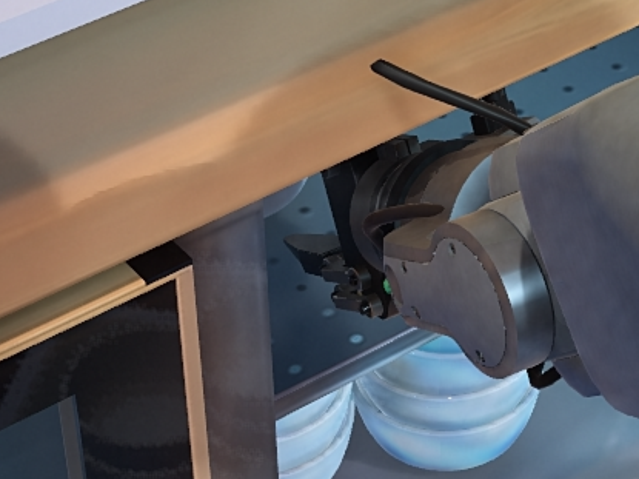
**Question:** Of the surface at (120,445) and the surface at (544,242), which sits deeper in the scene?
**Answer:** surface at (120,445)

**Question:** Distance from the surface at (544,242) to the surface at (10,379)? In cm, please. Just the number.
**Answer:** 21.3

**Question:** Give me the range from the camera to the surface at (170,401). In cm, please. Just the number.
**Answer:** 83.9

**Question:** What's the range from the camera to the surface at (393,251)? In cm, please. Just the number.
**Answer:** 81.2

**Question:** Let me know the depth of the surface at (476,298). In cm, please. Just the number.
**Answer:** 75.3

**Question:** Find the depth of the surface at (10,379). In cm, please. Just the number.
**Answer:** 78.2

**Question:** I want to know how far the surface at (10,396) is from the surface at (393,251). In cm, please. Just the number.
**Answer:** 14.8

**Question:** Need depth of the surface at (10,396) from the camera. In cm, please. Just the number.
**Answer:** 78.6

